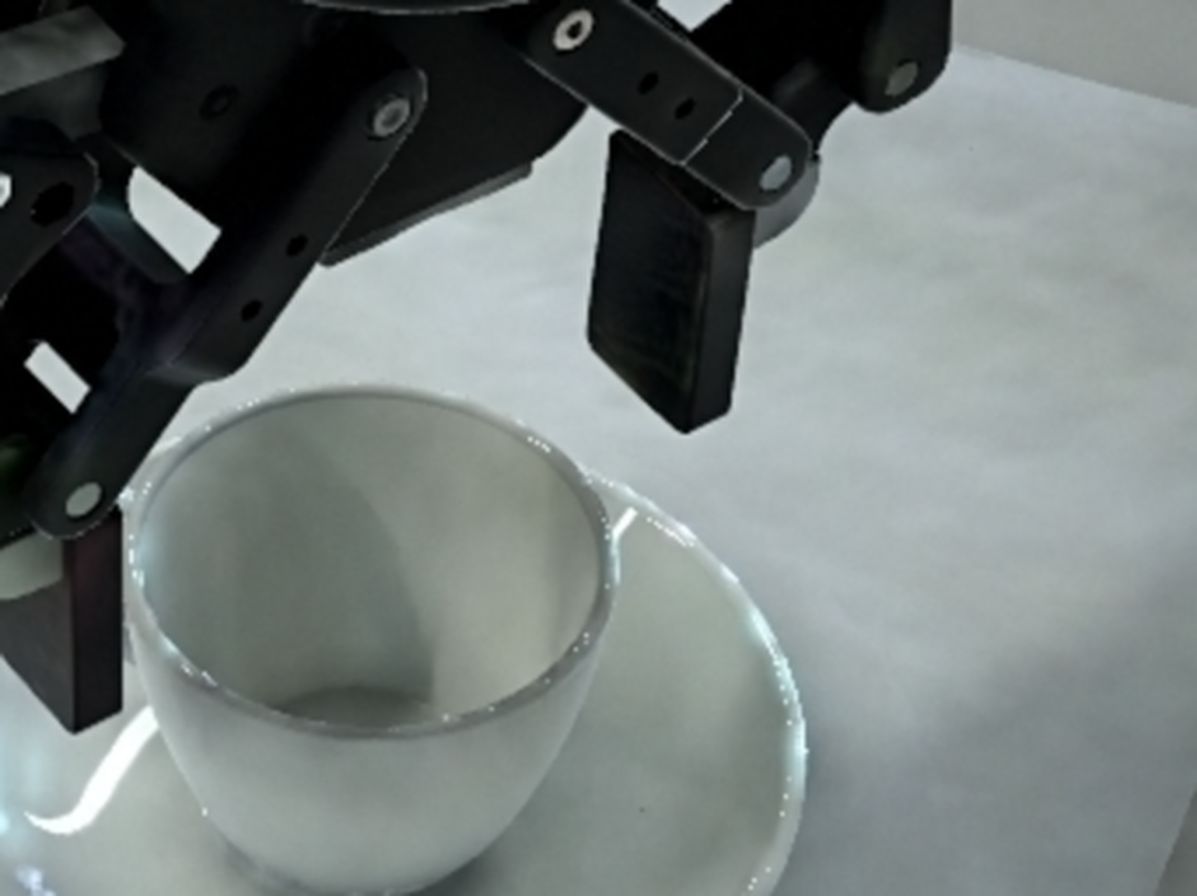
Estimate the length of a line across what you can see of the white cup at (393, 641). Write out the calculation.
True size ≈ 6.5 cm
Opposite edges: (267, 395), (495, 839)
Size in the image = √((495 - 267)² + (839 - 395)²) = 499 px
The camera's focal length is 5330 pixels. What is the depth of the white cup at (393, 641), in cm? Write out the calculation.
Depth = focal length · true size / size in the image = 5330 · 6.5 / 499 = 69.4 cm
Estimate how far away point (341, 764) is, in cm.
65.8
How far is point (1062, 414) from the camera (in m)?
0.76
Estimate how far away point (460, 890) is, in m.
0.70
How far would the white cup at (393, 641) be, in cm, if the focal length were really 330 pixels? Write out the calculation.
Depth = focal length · true size / size in the image = 330 · 6.5 / 499 = 4.3 cm
